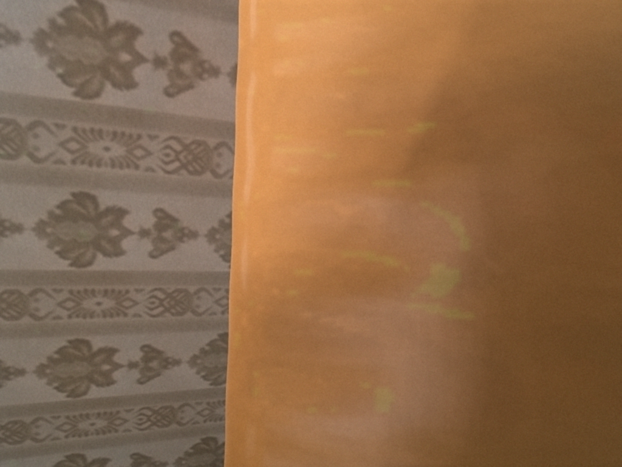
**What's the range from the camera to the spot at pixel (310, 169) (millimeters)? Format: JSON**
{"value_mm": 54}

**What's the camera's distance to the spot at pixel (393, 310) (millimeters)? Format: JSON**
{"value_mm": 50}

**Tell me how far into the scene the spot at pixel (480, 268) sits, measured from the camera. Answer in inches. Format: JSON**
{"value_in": 1.9}

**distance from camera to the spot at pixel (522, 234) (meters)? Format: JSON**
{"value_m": 0.046}

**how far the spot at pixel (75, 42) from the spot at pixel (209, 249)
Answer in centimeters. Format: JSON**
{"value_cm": 19.3}

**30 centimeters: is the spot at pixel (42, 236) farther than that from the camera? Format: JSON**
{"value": true}

